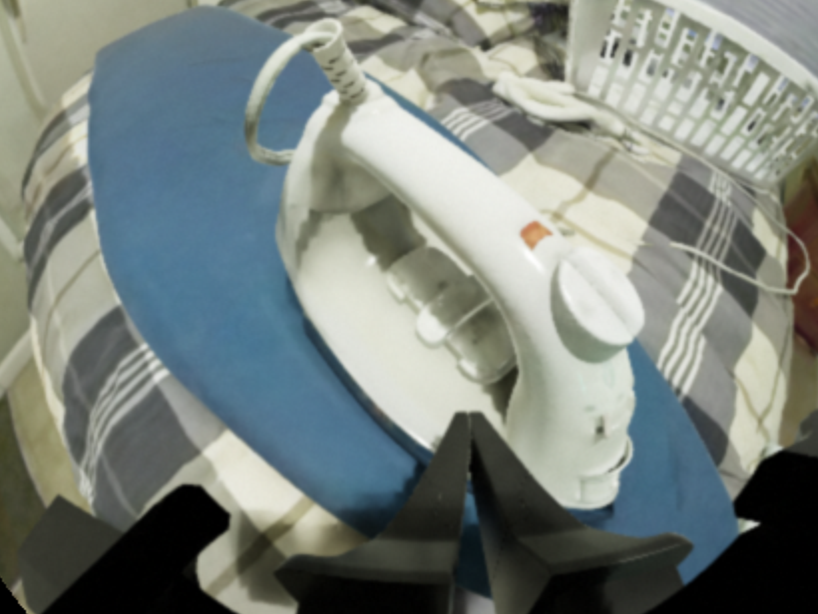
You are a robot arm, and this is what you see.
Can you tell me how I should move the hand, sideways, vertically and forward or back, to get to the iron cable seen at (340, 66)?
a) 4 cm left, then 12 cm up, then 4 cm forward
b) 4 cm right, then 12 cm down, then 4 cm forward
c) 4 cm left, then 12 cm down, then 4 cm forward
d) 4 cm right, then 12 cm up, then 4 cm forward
a
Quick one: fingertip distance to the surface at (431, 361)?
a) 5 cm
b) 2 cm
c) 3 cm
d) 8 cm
a
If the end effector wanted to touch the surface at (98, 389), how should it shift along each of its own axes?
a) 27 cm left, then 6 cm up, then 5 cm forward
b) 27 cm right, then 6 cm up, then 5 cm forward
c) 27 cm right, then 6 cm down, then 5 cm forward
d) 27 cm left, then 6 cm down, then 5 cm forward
d
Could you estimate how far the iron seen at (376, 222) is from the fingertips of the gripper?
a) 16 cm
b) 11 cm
b
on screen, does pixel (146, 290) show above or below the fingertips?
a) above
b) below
a
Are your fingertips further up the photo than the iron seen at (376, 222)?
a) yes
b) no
b
